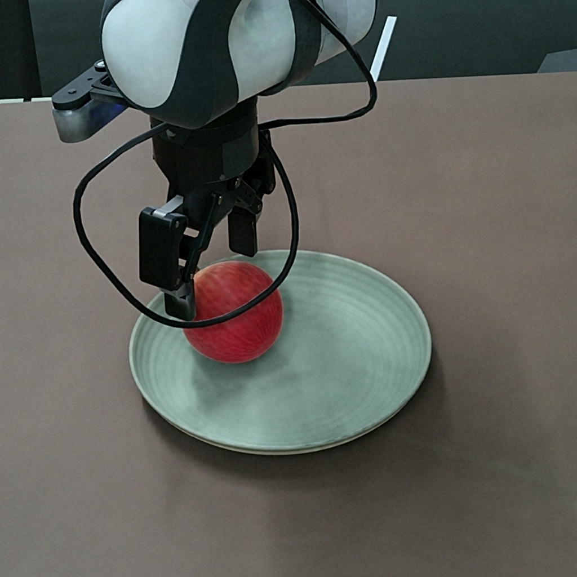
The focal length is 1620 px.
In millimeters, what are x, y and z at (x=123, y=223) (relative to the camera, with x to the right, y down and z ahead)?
(-142, -55, 1386)

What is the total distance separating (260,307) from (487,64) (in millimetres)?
1877

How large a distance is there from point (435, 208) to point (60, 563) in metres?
0.48

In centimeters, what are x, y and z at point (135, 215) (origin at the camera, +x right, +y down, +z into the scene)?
(-13.2, -6.3, 139.5)

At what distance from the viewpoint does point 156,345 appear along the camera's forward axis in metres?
1.24

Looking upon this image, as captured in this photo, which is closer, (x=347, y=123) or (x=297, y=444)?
(x=297, y=444)

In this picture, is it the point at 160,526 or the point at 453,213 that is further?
the point at 453,213

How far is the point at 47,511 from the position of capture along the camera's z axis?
3.700ft

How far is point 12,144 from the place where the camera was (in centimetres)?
148.6

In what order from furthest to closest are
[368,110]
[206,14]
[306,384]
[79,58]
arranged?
[79,58] > [306,384] > [368,110] > [206,14]

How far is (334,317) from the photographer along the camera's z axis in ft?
4.18

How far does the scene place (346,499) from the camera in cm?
112.9

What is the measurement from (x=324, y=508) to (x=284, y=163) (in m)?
0.42

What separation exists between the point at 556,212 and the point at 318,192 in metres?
0.21

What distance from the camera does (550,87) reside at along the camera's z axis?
153.4 centimetres

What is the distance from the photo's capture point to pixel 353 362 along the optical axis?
123.3 cm

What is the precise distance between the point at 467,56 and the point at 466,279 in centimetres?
175.6

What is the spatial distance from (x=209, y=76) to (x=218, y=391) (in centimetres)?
35.9

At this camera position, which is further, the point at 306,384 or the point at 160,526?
the point at 306,384

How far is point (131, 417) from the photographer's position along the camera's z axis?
1200mm

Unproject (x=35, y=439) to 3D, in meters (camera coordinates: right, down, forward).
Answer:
(-0.185, 0.111, 1.184)

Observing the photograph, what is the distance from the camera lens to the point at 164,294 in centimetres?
117.8

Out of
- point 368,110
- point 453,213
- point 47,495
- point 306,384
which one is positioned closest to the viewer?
point 368,110
